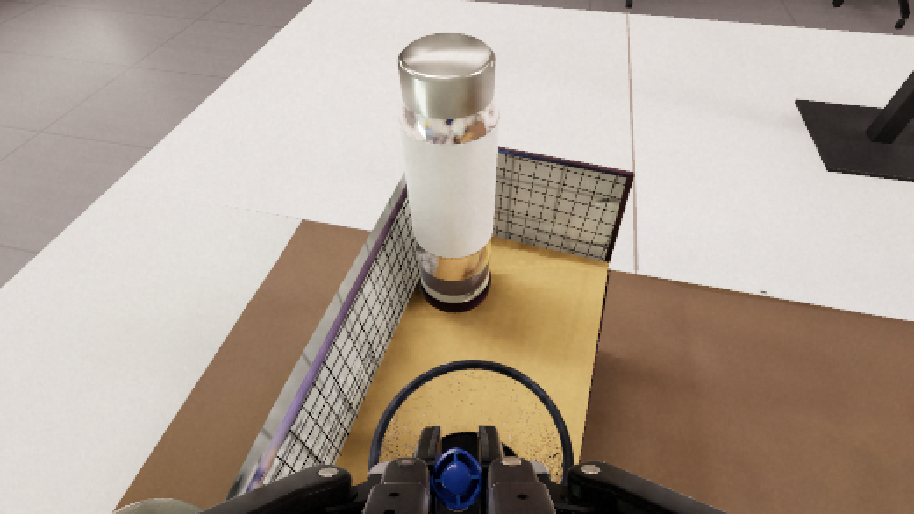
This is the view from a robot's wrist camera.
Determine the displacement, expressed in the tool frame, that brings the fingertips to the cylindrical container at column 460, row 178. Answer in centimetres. Right 0.1 centimetres, up 12.3 centimetres, forward 8.0 centimetres
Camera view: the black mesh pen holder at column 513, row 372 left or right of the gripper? Right
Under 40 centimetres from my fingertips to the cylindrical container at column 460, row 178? Yes
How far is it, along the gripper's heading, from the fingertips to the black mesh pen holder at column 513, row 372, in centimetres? About 5.9 centimetres
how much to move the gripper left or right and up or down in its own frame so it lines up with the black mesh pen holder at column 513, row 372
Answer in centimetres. Right 2.7 centimetres, up 1.8 centimetres
